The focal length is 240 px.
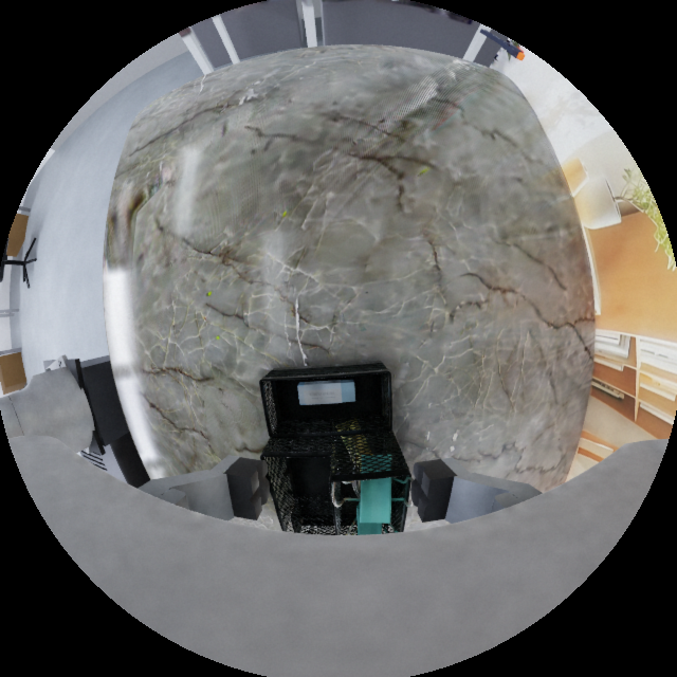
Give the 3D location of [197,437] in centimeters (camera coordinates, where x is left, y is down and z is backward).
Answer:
(16.3, 11.4, -22.6)

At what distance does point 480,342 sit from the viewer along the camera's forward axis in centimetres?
21.2

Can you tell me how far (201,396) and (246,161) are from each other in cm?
25.7

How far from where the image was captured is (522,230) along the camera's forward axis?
0.646 ft

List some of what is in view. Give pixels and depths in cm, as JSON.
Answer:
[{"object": "black mesh desk organizer", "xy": [315, 463], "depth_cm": 22.4}, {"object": "eraser", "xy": [332, 387], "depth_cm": 20.4}]

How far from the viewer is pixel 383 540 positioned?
28 millimetres

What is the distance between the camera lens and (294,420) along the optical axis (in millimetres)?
215

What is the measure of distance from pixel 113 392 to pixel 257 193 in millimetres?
415

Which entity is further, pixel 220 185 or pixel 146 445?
pixel 146 445

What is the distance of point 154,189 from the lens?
0.634 ft

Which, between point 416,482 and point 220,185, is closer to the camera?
point 416,482

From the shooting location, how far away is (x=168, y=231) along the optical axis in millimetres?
200

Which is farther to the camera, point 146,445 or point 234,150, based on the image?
point 146,445

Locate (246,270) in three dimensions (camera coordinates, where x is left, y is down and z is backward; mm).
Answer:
(86, -64, -206)

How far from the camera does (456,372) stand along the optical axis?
21.5 centimetres

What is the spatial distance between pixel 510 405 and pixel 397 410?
5.63 inches

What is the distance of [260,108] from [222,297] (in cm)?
24.3

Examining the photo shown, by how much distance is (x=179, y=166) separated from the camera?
0.625ft
